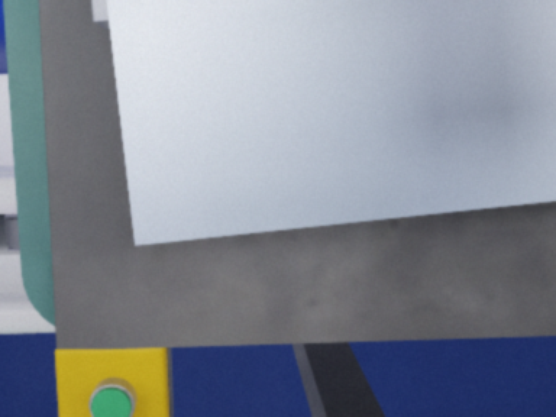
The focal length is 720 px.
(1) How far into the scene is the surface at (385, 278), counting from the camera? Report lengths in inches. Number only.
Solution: 13.7
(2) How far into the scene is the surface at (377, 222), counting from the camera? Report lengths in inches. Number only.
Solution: 13.6
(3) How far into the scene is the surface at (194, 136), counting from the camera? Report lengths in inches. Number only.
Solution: 6.8
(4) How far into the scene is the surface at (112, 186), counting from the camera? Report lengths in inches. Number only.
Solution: 13.1
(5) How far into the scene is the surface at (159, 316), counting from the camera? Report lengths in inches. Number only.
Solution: 13.5
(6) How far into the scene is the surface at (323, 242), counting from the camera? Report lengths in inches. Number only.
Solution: 13.6
